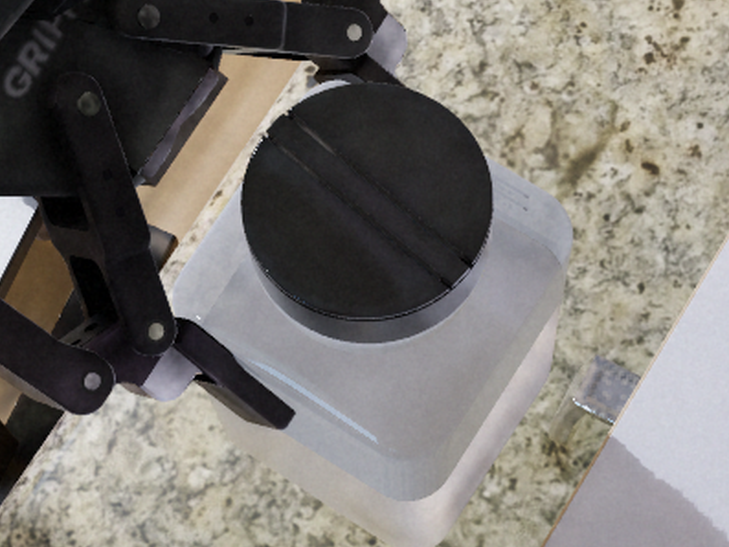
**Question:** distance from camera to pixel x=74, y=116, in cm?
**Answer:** 47

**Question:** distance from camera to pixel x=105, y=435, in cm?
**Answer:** 132

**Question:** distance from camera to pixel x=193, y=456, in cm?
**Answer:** 132

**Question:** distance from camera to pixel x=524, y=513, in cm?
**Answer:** 130

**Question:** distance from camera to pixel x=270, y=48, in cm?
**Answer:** 50

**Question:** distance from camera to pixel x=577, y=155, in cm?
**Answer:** 137

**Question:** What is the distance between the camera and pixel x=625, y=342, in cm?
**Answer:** 133

